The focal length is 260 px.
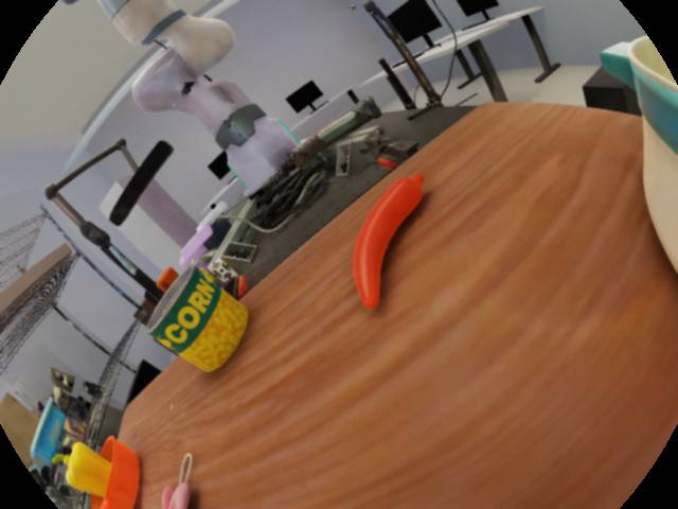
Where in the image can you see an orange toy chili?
[377,224]

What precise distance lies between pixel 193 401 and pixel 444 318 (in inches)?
7.26

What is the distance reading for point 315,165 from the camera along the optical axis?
0.401 meters

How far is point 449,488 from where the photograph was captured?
0.157 ft

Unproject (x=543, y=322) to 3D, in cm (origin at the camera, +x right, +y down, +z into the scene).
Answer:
(6.7, 2.2, 6.4)

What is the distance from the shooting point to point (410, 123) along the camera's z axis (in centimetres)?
42.5

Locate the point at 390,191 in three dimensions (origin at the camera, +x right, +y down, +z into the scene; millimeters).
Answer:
(30, -36, 146)

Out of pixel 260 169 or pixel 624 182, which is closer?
pixel 624 182

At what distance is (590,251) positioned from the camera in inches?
2.53

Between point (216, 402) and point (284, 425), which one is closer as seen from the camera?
point (284, 425)

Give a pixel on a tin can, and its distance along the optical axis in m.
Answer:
[195, 321], 0.149 m

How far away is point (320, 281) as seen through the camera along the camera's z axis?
163mm

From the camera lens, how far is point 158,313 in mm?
175

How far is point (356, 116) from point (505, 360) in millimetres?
414

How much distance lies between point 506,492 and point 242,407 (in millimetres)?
132

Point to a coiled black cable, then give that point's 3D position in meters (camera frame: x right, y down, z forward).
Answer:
(267, 221), at (-0.122, -0.057, 0.432)

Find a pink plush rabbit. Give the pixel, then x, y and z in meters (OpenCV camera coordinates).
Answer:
[181,494], at (-0.085, 0.130, 0.079)

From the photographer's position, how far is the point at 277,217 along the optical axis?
1.334 feet

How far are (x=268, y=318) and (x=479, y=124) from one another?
0.225 m

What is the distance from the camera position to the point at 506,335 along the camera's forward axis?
7.1 centimetres

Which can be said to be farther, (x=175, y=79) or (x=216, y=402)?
(x=175, y=79)
